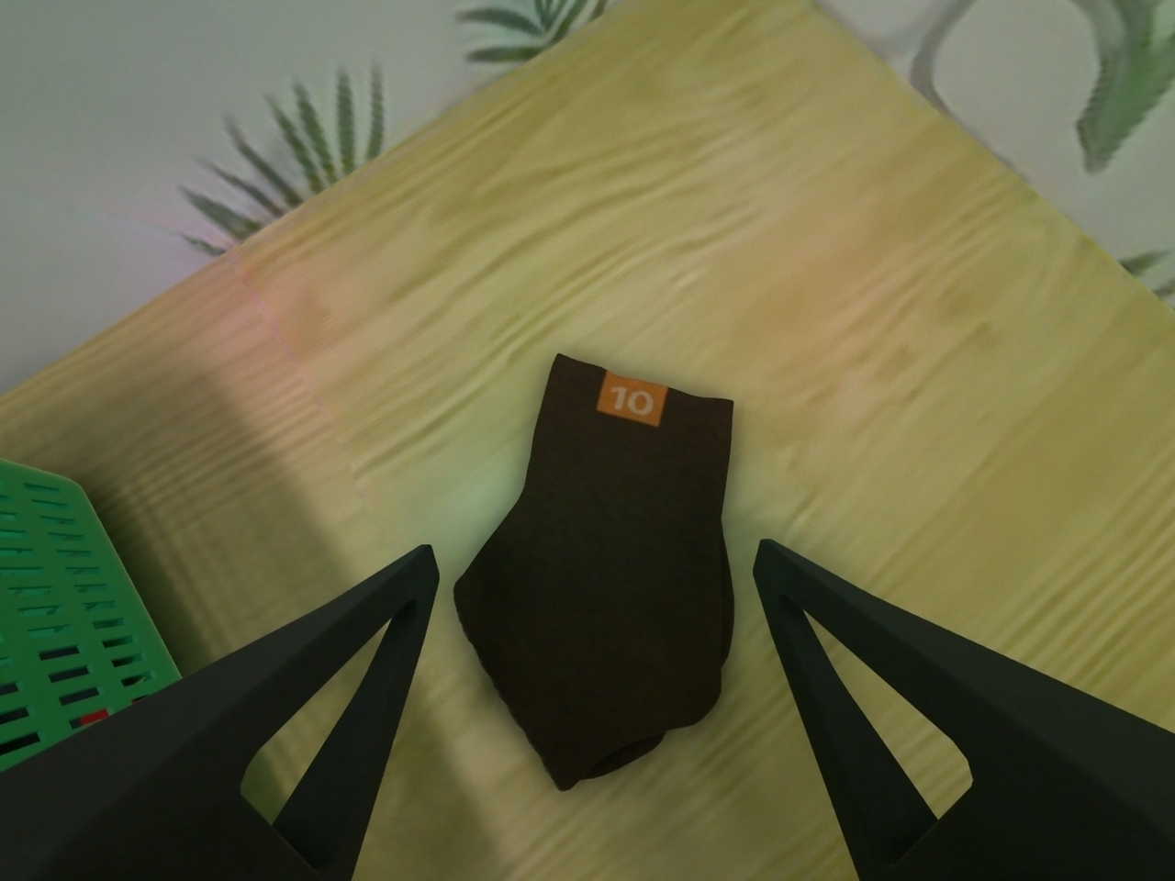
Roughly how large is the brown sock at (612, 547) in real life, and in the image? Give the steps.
True span ≈ 15.0 cm
Edges: (549, 777), (657, 383)
Apparent span = √((657 - 549)² + (777 - 383)²) = 409 px
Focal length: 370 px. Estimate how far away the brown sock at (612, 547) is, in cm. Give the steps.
Distance = focal length · true span / apparent span = 370 · 15.0 / 409 = 13.6 cm
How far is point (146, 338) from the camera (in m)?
0.175
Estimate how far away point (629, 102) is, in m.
0.198
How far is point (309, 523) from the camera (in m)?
0.158
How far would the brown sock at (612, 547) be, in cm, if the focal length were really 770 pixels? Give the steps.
Distance = focal length · true span / apparent span = 770 · 15.0 / 409 = 28.2 cm
